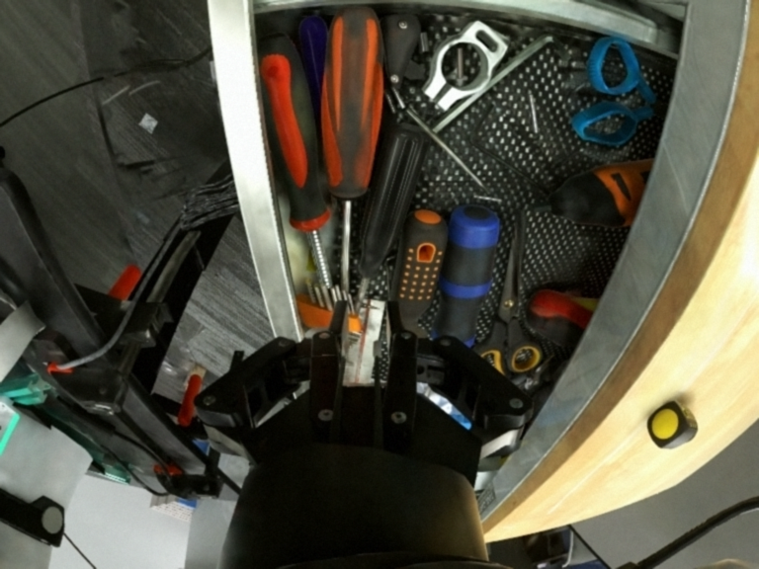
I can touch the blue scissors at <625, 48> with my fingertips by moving 15.2 cm to the right, 16.9 cm up and 0.8 cm forward.
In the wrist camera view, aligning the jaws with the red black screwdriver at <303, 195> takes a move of 3.7 cm to the left and 6.7 cm up.
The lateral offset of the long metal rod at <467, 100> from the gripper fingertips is 5.7 cm to the right.
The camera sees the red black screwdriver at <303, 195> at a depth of 20.4 cm.
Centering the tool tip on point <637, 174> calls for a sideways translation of 17.0 cm to the right.
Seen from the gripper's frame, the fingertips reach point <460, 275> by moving 5.9 cm to the right, 1.4 cm up and 2.4 cm forward.
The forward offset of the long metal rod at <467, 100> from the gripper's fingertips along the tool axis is 2.3 cm.
